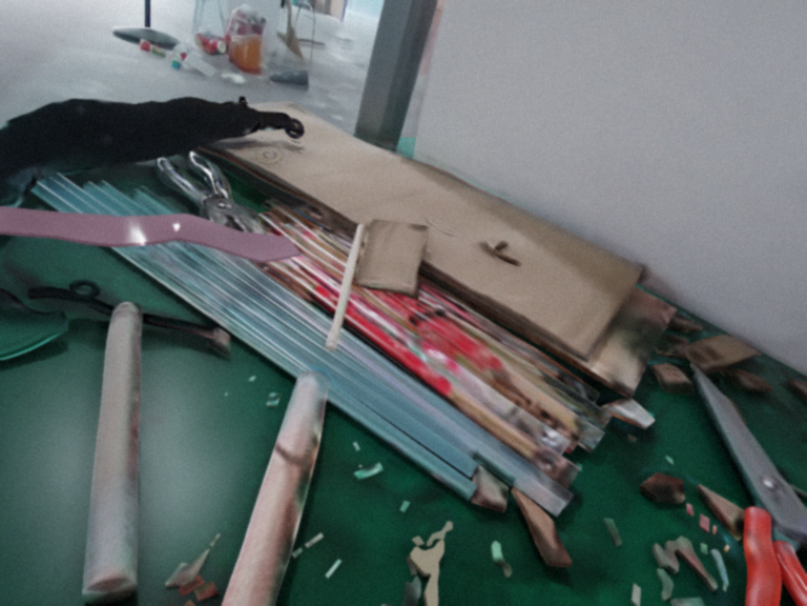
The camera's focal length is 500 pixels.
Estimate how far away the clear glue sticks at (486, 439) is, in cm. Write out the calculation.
Actual span: about 13.1 cm
Edge pixels: (340, 328), (569, 502)
Span in pixels = sqrt((569 - 340)^2 + (502 - 328)^2) = 288 px
Distance = focal length * actual span / span in pixels = 500 * 13.1 / 288 = 22.7 cm
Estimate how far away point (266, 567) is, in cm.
14.5
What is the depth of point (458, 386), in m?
0.248
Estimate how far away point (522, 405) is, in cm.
24.7
